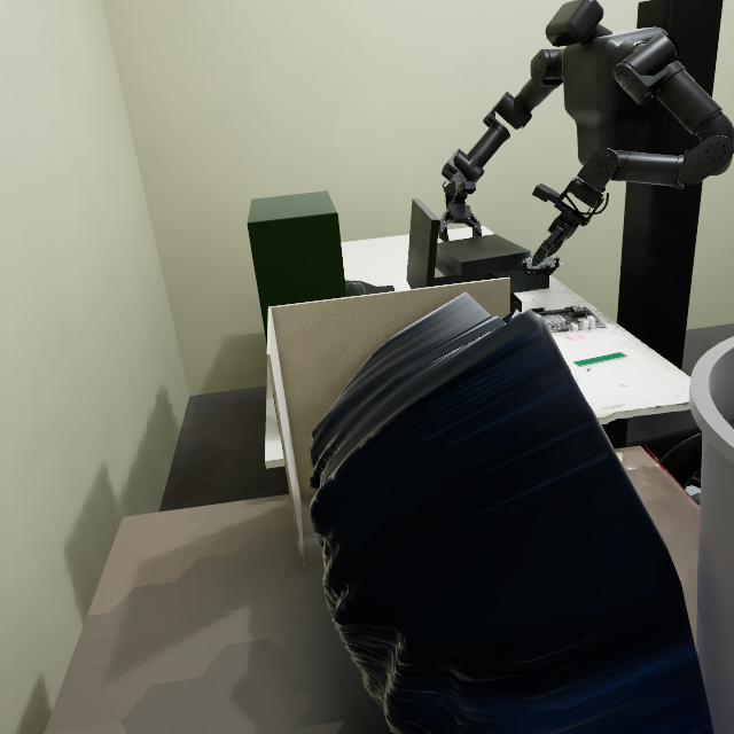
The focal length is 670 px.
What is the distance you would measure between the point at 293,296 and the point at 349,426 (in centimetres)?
56.4

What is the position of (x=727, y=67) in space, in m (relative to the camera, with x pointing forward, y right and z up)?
(3.117, 1.674, 1.392)

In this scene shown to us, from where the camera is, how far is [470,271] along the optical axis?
6.841 feet

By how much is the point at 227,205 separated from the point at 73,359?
143.8 cm

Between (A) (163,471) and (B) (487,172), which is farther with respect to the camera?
(B) (487,172)

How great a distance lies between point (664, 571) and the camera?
669mm

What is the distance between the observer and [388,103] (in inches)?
118.01

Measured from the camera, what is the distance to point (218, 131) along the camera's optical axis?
295.6 centimetres

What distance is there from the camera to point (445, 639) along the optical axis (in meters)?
0.742

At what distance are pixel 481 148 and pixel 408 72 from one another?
77.9 cm

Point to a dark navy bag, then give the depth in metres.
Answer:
(538, 569), 0.730 metres

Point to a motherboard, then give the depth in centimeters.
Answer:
(556, 317), 190.2 centimeters

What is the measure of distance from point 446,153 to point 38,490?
7.626ft

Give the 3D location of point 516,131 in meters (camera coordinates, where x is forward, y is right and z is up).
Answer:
(3.115, 0.694, 1.093)

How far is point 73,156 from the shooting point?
82.29 inches

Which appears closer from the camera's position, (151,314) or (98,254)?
(98,254)

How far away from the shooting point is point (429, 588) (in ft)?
2.578

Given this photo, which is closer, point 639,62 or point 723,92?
point 639,62

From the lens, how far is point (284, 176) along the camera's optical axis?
3067 mm
